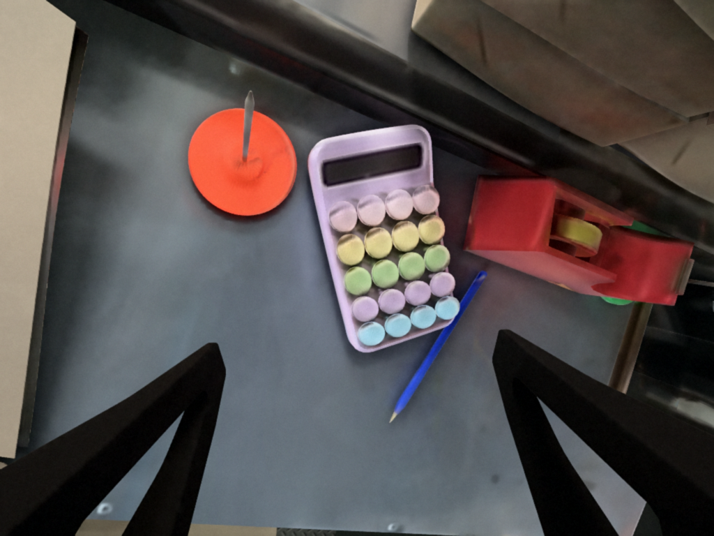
Along the approach direction, how far must the gripper still advance to reach the orange receipt spike at <259, 178>?
A: 54 centimetres
B: 14 centimetres
C: 22 centimetres
D: 34 centimetres
B
Estimate the distance between the fingertips and the lilac calculator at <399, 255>.
A: 14 centimetres
B: 21 centimetres
C: 10 centimetres
A
Is the blue pen at <473, 289> less than 40 centimetres from the gripper's fingertips?
A: Yes
B: No
A
Give the lateral move that would center the gripper on the spot at <272, 45>.
A: 4 centimetres to the left
B: 4 centimetres to the right
A
how far ahead of the gripper tips is the red tape dispenser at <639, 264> along its axis
A: 14 centimetres
B: 9 centimetres
A
Please check if the fingers are aligned to the orange receipt spike at <259, 178> within 3 centimetres.
A: No
B: Yes
A
Figure out whether the red tape dispenser lies left or right of the hand.
A: right
B: left
A
